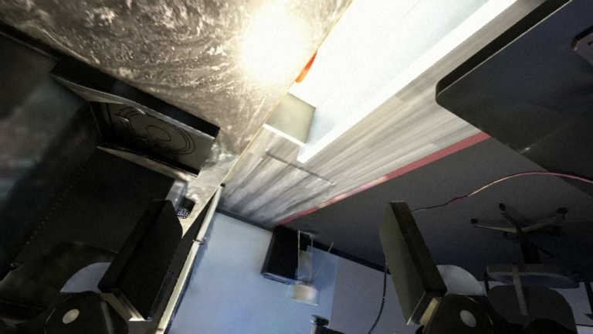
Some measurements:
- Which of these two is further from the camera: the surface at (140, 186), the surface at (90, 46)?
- The surface at (140, 186).
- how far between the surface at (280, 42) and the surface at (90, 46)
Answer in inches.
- About 11.2 inches.
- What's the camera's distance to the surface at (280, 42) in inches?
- About 11.3 inches.
